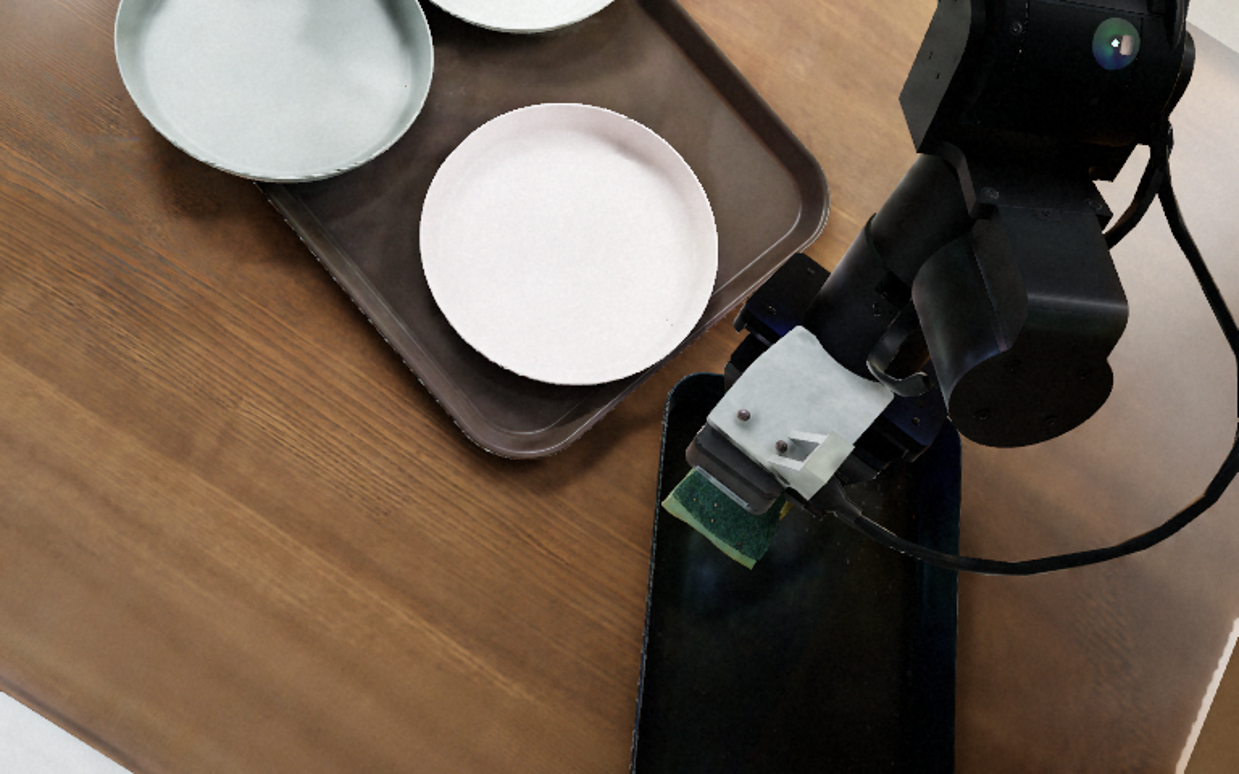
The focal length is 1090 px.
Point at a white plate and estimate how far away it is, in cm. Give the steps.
Location: (592, 263)
Edges: (464, 139), (674, 348)
Apparent size = sqrt((674 - 464)**2 + (348 - 139)**2) = 296 px
Actual size ~ 18.5 cm
Depth = focal length * actual size / apparent size = 1090 * 18.5 / 296 = 68.1 cm
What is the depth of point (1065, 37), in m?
0.356
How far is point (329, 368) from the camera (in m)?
0.651
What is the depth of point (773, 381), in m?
0.452
